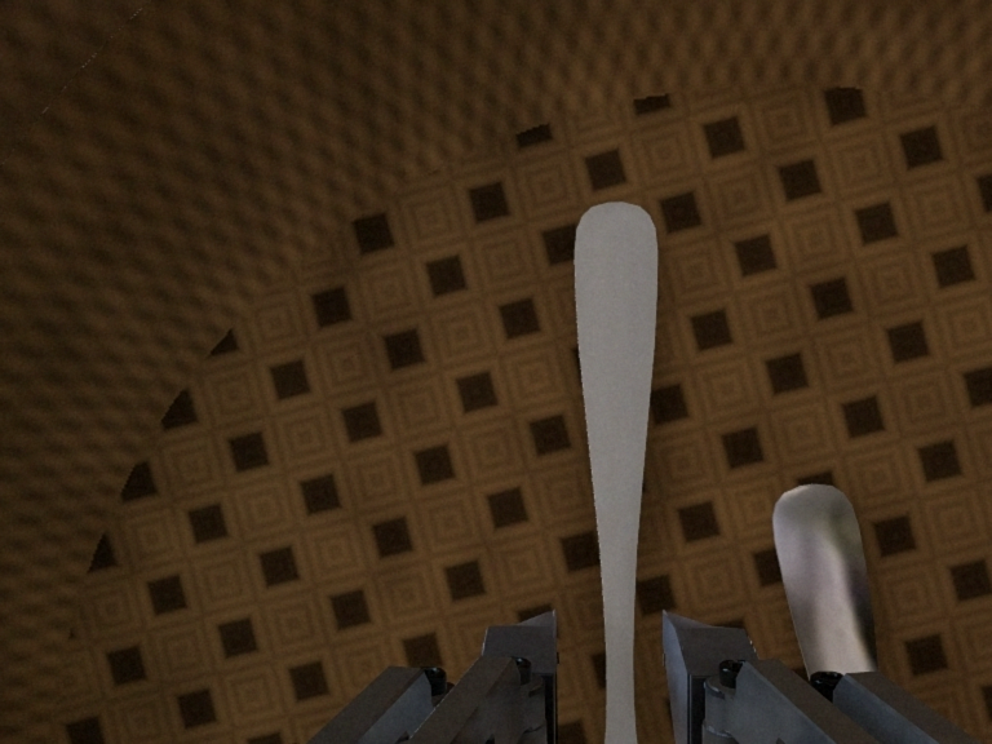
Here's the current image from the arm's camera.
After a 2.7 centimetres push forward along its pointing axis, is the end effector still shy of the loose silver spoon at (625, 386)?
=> No
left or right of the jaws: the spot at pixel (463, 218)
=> left
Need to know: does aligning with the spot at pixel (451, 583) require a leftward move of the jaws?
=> Yes
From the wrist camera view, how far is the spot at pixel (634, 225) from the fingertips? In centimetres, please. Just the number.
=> 8.6
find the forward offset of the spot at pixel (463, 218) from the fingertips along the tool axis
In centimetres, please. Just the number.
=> 1.9
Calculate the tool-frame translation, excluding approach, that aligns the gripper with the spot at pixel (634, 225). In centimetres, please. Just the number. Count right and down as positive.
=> (0.6, -8.4)
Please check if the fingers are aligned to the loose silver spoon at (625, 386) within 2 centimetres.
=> No
